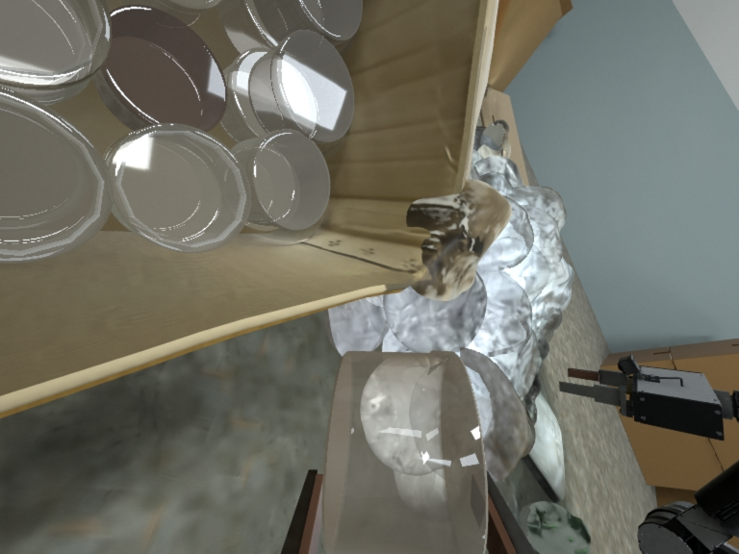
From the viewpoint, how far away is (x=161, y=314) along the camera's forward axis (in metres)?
0.137

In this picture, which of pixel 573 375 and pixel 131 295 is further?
pixel 573 375

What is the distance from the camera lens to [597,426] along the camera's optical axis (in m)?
1.221

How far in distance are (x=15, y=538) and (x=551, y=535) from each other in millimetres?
527

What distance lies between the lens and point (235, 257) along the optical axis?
0.251 metres

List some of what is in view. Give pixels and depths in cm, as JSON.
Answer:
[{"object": "clear container", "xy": [411, 445], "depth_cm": 11.1}]

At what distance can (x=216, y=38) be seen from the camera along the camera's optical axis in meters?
0.321

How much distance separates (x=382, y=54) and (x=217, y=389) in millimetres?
386

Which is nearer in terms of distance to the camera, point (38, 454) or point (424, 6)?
point (38, 454)

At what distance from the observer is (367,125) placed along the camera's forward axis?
30.9cm

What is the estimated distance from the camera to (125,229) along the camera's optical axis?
0.294m

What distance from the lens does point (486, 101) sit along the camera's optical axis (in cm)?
80.1

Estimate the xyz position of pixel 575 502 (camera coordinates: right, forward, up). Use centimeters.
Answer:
(59.4, 83.0, -64.9)

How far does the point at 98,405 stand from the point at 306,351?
0.682 ft

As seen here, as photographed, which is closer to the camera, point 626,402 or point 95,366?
point 95,366

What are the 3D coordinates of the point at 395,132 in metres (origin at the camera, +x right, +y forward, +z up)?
(0.026, 0.283, 0.142)

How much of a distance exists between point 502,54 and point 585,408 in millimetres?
1333

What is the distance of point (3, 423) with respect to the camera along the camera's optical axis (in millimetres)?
208
